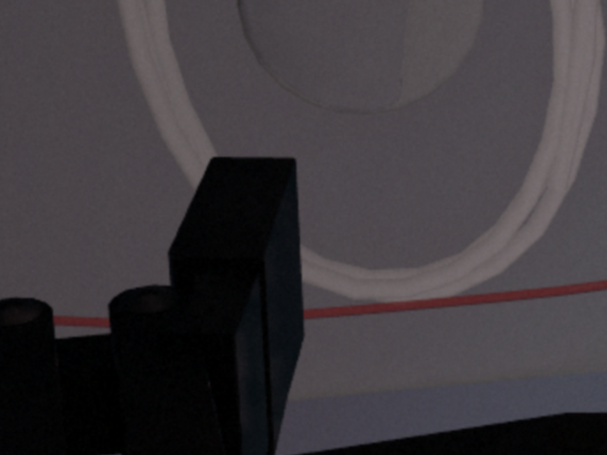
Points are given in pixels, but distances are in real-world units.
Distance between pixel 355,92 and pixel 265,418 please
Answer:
8.1 centimetres.
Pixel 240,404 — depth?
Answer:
15.8 centimetres.
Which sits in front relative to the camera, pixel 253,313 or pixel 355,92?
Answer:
Pixel 253,313.
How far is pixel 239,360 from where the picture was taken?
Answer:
15.7 centimetres.
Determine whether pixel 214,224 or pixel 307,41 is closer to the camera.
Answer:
Pixel 214,224.
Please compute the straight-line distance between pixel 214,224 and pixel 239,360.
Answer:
1.8 centimetres.
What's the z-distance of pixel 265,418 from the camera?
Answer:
17.0 centimetres.
